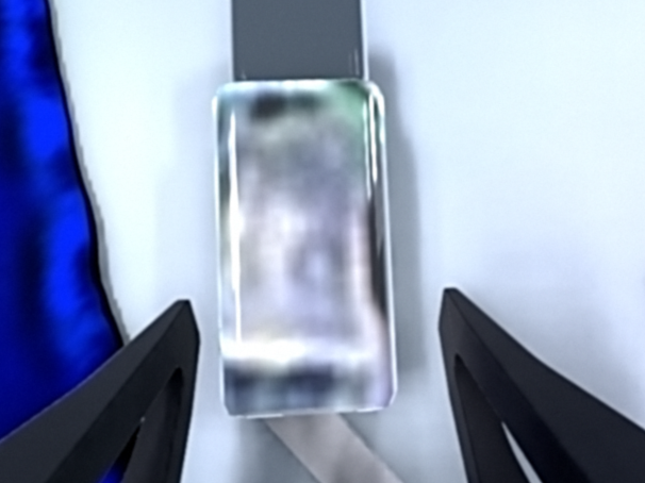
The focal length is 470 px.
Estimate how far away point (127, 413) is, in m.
0.075
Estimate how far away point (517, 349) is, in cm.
8.1
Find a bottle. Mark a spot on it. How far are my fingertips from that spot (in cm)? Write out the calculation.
Where the fingertips would meet: pixel (318, 312), depth ≈ 11.2 cm
Bottle: pixel (333, 220), depth ≈ 9.9 cm
Forward = object depth - fingertip depth = 9.9 - 11.2 = -1.3 cm
Right of the fingertips ≈ 0.4 cm
Down from the fingertips ≈ -2.2 cm
Total distance = sqrt(forward^2 + right^2 + down^2) = sqrt((-1.3)^2 + 0.4^2 + (-2.2)^2) = 2.6 cm
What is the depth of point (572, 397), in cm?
6.8
